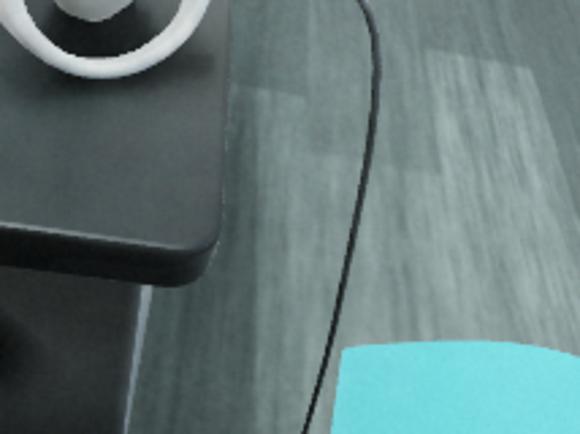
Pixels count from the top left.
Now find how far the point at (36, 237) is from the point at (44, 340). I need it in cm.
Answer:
10.1
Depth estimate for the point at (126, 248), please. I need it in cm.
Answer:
33.7
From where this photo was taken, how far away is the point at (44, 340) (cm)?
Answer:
42.0
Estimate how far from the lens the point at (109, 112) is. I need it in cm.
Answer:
39.4
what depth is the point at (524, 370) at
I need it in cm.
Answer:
15.6
